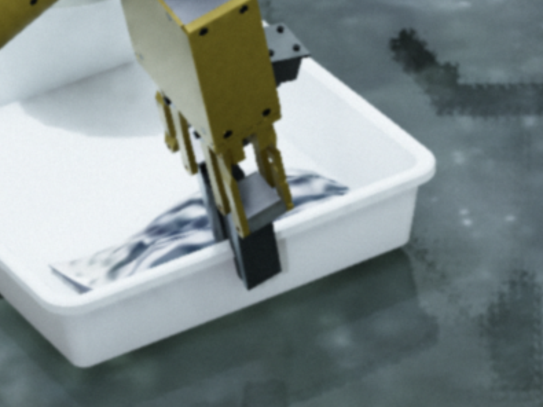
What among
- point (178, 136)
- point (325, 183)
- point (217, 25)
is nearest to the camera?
point (217, 25)

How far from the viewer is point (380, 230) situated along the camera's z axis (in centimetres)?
226.6

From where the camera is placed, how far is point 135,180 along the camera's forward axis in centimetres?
235.3

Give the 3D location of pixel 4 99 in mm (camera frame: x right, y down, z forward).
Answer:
(-156, -61, 2427)

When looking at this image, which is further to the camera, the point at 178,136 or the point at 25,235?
the point at 25,235

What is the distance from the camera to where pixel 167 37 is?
204.7 cm

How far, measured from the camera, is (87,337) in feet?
7.179

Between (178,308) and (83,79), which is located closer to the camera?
(178,308)

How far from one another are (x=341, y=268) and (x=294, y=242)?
1.81 inches

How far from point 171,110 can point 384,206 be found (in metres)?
0.173

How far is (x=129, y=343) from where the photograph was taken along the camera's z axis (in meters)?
2.209

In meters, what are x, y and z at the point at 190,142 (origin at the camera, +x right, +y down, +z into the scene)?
(-0.042, -0.032, 2.148)

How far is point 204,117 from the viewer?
6.766ft

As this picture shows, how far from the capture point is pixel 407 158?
227.2cm

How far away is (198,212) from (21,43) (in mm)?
191

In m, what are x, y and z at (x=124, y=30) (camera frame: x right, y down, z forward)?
(-0.087, -0.102, 2.455)

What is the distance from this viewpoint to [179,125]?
7.008 ft

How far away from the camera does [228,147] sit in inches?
81.92

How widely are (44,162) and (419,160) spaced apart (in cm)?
24.1

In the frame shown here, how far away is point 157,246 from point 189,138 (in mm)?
131

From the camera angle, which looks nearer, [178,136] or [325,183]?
[178,136]

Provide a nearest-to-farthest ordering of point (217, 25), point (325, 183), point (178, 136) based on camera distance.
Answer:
point (217, 25)
point (178, 136)
point (325, 183)

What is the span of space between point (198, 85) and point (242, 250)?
165mm
